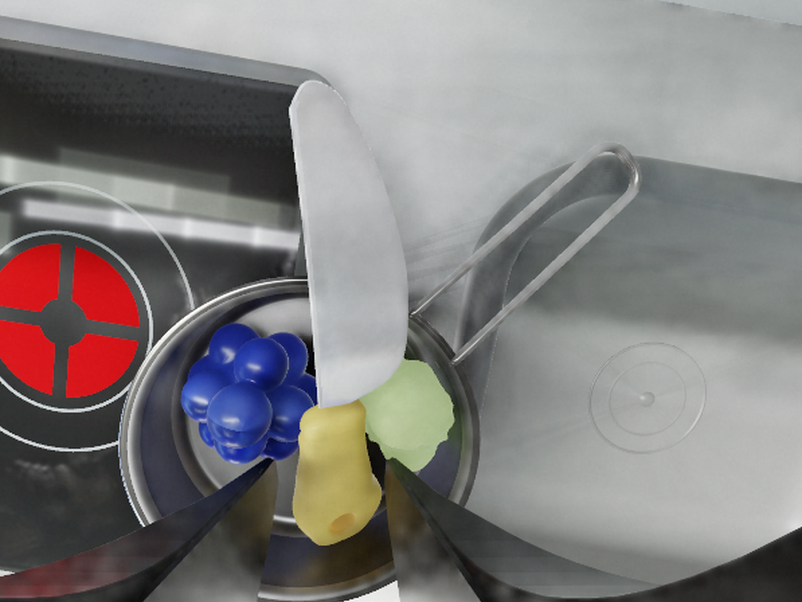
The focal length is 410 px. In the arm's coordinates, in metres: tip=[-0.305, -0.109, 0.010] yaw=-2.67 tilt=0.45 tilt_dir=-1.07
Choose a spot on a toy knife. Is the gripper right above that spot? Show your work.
Toy knife: at (340, 159)
Spot straight below the gripper: (332, 452)
Offset right in the picture ≈ 0.003 m
Offset up in the picture ≈ 0.083 m
Picture right, in the arm's axes = (cos(yaw), sin(yaw)) = (cos(-2.67), sin(-2.67)) = (-0.891, -0.454)
Picture up, in the arm's axes = (-sin(yaw), cos(yaw)) = (0.454, -0.891)
Move = offset right * picture right + offset up * picture up = 0.003 * (-0.891, -0.454) + 0.083 * (0.454, -0.891) = (0.035, -0.075) m
Target = tip + move = (-0.305, -0.109) + (0.035, -0.075) = (-0.270, -0.184) m
Distance to move = sqrt(0.035^2 + (-0.075)^2) = 0.083 m
Lined up (within 0.02 m)? 0.083 >= 0.02, so no
